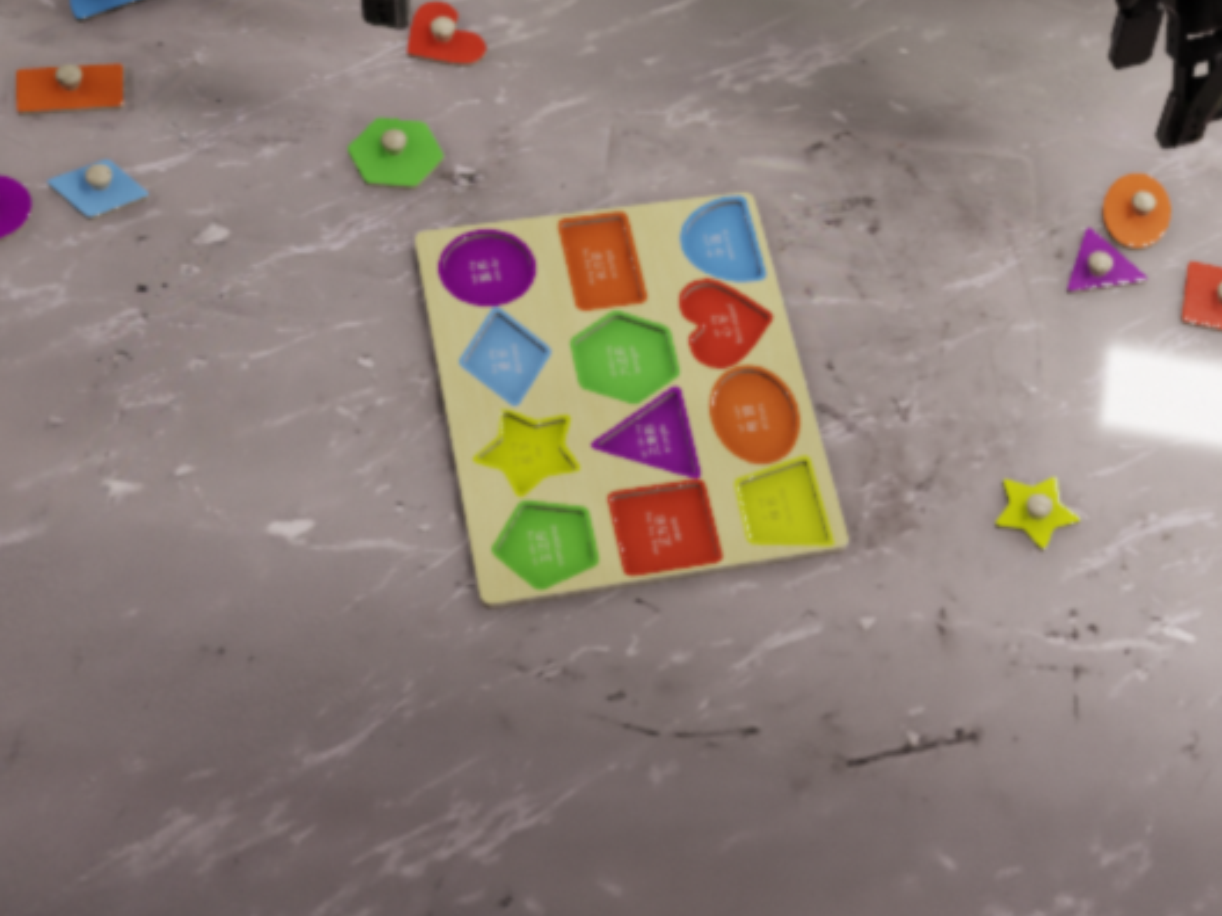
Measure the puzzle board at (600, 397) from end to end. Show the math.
Physical span ≈ 18.0 cm
Edge pixels: (447, 425), (799, 361)
Apparent span = √((799 - 447)² + (425 - 361)²) = 358 px
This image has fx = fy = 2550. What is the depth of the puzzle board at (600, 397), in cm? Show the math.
Distance from the camera = focal length × physical span / apparent span = 2550 × 18.0 / 358 = 128.2 cm
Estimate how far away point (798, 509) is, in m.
1.261
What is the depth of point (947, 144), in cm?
141.4
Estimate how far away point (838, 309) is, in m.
1.338
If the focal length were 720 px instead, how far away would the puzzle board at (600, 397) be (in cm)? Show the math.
Distance from the camera = focal length × physical span / apparent span = 720 × 18.0 / 358 = 36.2 cm
